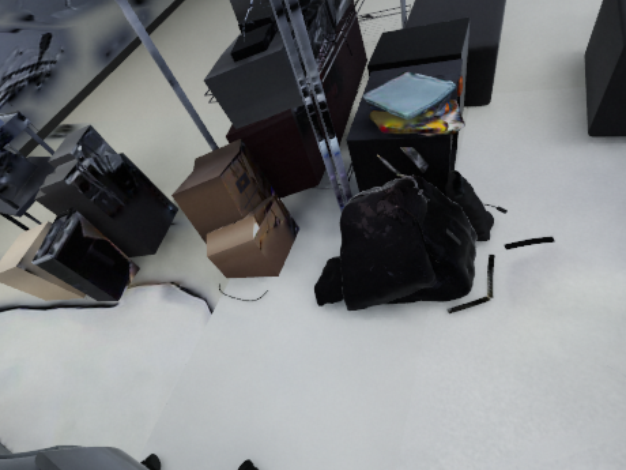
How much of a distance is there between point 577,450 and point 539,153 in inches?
42.40

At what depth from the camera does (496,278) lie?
1266mm

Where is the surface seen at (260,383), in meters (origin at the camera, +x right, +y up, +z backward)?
(-0.205, -0.552, -1.242)

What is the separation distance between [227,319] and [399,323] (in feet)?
2.299

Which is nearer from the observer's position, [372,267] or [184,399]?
[372,267]

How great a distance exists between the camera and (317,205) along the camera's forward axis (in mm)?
1683

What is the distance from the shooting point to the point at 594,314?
1136 millimetres

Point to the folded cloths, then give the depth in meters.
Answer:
(432, 111), 1.065 meters

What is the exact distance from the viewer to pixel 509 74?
6.084ft

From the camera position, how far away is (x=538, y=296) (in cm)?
120.1

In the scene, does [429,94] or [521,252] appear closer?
[429,94]

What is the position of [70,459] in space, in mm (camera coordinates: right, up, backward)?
(-482, -444, -609)

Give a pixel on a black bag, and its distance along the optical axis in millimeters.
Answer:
[455, 183], 1154 millimeters

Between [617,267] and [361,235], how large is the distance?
79.7 cm

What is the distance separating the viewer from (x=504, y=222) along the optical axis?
1381 millimetres

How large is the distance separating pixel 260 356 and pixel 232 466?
0.364 metres

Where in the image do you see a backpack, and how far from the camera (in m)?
(437, 244), 1.083 m

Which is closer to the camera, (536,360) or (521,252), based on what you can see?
(536,360)

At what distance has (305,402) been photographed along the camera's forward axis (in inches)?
46.06

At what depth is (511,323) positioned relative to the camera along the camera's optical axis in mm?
1172
